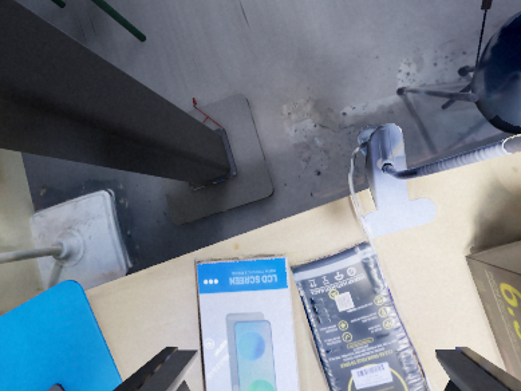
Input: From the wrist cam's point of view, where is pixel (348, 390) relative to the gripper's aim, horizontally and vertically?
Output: Right by 0.043 metres / down by 0.108 metres
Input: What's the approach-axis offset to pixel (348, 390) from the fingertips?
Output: 0.168 metres
